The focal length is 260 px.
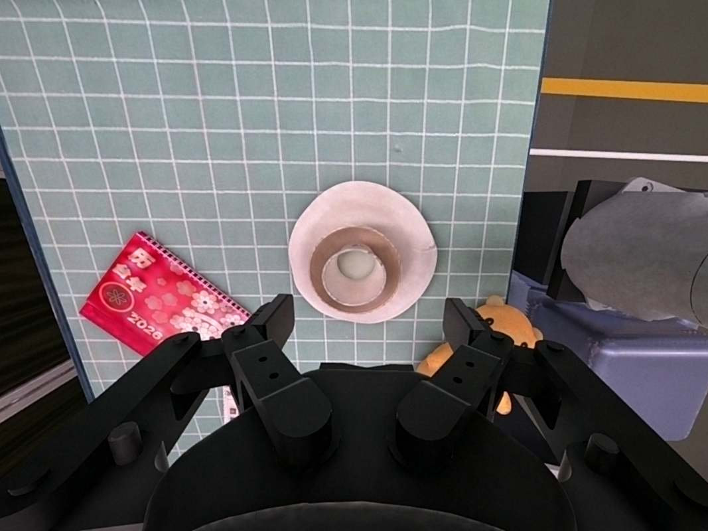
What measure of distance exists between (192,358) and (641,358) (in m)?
0.579

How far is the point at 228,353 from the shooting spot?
3.57 inches

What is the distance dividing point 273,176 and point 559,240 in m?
0.421

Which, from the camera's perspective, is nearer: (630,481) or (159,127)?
(630,481)

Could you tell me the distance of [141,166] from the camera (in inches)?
14.41

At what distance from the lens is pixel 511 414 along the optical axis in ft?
1.898

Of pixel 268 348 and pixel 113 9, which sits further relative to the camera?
pixel 113 9

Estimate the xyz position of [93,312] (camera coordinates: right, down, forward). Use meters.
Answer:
(-0.396, 0.073, 0.423)

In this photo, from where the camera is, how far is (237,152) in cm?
35.2

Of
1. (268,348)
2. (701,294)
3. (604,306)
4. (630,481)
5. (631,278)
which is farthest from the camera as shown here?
(604,306)

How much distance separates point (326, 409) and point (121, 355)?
21.90 inches

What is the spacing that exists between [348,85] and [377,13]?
8.2 cm

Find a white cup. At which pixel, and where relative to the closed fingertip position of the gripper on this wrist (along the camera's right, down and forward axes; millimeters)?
(361, 282), offset (4, 0, 210)

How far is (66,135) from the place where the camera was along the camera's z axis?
362mm

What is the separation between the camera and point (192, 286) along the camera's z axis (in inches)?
15.58

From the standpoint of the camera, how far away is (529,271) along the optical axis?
0.408 m

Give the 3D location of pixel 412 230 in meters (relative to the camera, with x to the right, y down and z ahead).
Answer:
(0.083, -0.048, 0.349)

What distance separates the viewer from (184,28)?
12.55 inches
